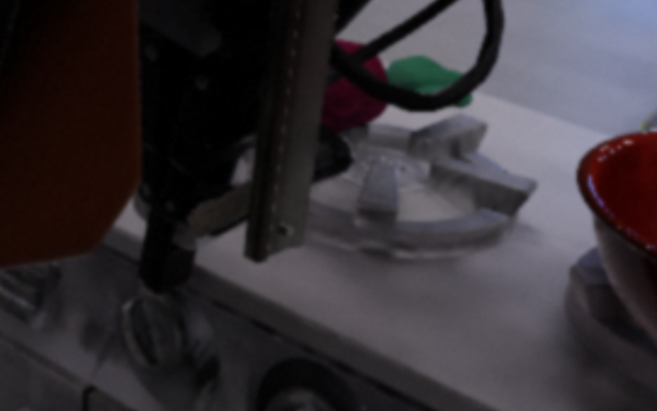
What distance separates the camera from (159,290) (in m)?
0.500

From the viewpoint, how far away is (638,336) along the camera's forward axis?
49.4 centimetres

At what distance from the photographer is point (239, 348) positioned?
0.527 metres

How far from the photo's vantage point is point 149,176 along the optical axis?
1.573 ft

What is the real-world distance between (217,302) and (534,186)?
15.5 centimetres

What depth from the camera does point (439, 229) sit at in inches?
21.95

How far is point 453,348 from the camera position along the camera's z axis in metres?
0.489

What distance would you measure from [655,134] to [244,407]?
19.9cm

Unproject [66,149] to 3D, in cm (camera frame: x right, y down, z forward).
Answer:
(-4.9, -1.0, 23.3)

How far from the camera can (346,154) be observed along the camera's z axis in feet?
1.470

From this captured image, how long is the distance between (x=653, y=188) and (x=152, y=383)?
229mm

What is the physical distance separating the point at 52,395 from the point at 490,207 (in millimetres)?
228

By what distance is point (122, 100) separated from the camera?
0.792 feet

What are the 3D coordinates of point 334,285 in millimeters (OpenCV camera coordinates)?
(2, 33, 522)
